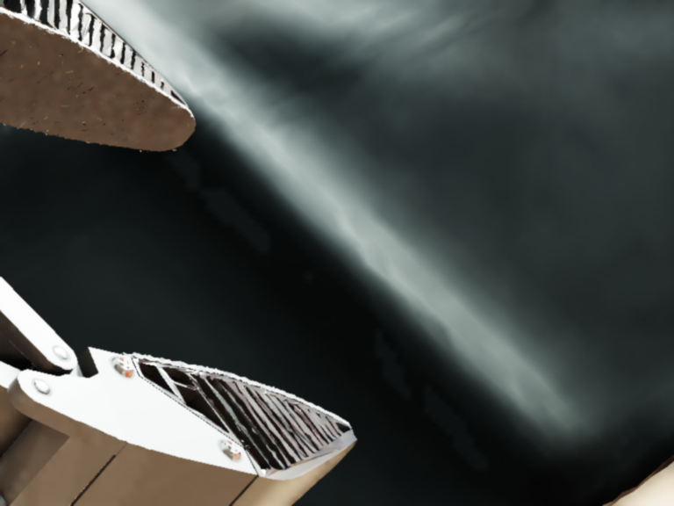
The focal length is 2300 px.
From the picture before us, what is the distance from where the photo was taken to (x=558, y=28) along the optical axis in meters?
0.643

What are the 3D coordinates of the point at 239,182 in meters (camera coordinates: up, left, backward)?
(0.018, 0.025, -0.598)

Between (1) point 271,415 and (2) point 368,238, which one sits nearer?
(1) point 271,415

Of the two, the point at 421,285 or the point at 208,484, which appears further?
the point at 421,285

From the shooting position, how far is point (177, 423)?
0.410m

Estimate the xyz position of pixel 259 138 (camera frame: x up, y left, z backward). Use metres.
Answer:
(0.030, 0.021, -0.610)

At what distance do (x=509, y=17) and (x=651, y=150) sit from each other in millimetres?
64

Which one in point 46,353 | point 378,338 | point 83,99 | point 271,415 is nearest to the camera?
point 46,353

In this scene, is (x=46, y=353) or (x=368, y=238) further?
(x=368, y=238)

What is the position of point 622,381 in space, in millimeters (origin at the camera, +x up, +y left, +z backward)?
(-31, -69, -557)

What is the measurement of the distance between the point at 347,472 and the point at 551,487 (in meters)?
0.048

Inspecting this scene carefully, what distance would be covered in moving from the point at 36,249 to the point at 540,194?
131 mm

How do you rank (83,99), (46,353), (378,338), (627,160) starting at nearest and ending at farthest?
(46,353), (83,99), (378,338), (627,160)

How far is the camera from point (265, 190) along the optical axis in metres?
0.595

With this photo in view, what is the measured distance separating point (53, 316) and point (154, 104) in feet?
0.272

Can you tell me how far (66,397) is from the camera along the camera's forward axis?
1.292 feet

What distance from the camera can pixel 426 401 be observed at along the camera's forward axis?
1.803 ft

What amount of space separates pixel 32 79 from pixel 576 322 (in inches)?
6.08

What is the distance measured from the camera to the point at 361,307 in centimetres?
56.8

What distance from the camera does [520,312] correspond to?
0.573m

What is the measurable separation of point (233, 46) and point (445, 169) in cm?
7.4

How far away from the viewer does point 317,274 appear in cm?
57.7

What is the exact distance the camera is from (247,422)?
426 millimetres
